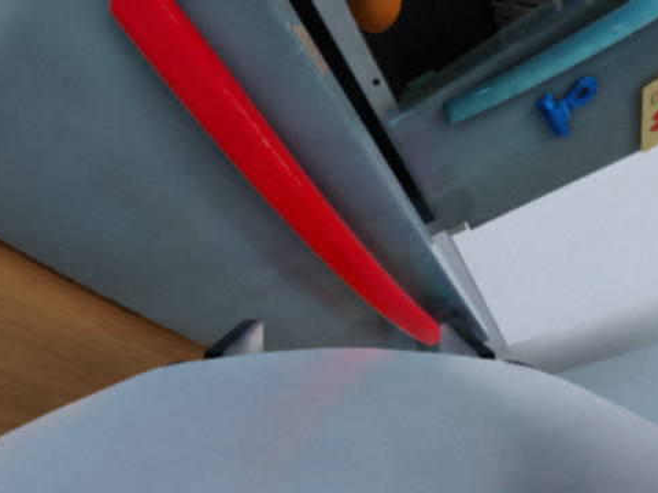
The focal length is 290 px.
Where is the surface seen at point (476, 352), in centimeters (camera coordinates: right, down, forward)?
(5.2, 3.7, 9.6)

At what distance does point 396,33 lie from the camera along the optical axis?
1.288 ft

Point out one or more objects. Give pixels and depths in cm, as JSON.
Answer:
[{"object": "blue clip magnet", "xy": [551, 110], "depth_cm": 23.5}]

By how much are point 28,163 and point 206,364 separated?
0.469 feet

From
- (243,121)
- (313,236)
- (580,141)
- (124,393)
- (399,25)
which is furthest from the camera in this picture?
(399,25)

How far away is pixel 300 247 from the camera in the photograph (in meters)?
0.168

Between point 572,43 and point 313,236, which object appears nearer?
point 313,236

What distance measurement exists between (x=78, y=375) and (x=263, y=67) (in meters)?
0.195

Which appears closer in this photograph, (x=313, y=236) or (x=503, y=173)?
(x=313, y=236)

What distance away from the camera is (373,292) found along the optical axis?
16.5cm

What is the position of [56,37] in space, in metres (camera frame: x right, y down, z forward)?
(-0.092, -0.072, 0.115)

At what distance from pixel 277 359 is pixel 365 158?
95 millimetres

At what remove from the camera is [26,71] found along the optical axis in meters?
0.123

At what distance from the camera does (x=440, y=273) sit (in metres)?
0.179

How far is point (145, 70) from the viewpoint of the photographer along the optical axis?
11.8cm

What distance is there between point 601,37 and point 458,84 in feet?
0.320

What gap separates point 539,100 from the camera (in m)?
0.236

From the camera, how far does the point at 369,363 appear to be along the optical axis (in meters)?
0.060
